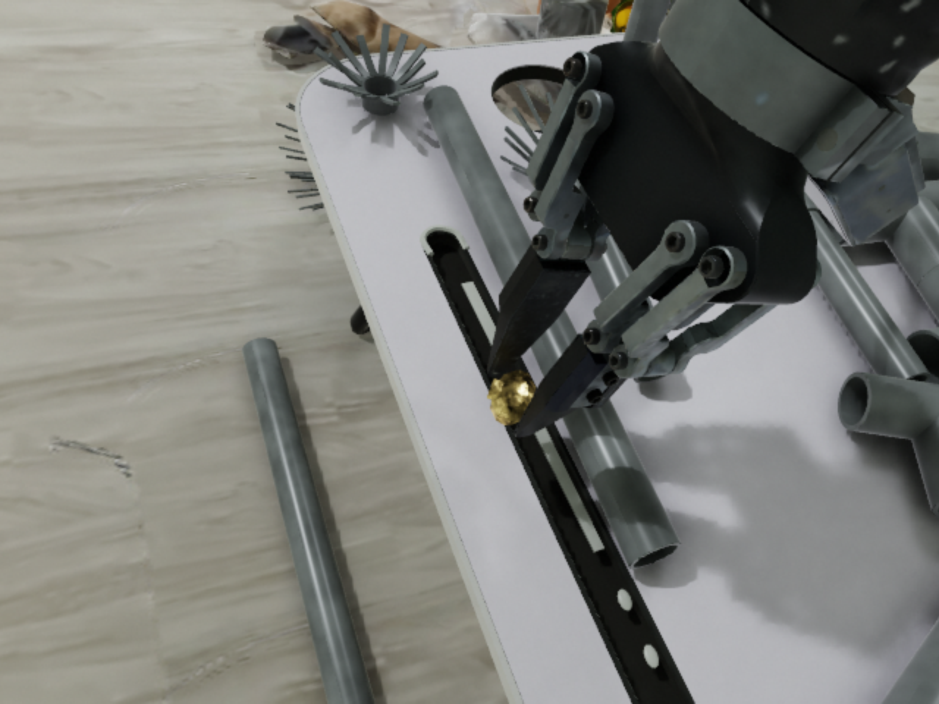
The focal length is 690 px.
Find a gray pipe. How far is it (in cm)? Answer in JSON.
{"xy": [608, 456], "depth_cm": 27.2}
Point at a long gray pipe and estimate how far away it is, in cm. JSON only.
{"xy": [270, 409], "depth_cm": 51.5}
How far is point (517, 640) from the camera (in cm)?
24.6
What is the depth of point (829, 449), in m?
0.318
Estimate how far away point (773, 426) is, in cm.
32.0
